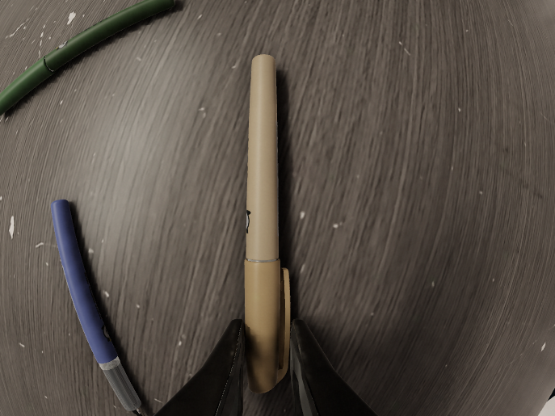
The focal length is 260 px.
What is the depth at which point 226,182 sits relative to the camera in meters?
0.10

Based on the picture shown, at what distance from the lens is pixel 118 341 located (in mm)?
99

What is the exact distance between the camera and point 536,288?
4.28 inches

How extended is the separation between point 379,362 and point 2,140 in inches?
9.99

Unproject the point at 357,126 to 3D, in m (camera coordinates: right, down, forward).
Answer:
(0.034, -0.035, 0.104)

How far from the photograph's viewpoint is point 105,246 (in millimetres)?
99

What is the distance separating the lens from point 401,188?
0.343 ft

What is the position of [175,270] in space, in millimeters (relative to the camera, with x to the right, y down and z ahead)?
(-42, 26, 101)

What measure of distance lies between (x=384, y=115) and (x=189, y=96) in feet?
0.28

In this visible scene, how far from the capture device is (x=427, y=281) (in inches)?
4.13

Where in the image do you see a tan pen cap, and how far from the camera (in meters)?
(266, 367), 0.087 meters

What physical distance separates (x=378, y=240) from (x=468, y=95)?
0.10 meters

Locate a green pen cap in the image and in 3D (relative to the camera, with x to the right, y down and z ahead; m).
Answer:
(16,92), at (-0.153, -0.068, 0.086)

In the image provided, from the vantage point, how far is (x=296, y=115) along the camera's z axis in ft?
0.34

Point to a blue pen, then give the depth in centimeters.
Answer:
(104, 357), 8.8 centimeters

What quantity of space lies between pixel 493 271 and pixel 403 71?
0.12 m

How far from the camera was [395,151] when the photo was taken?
0.343 feet
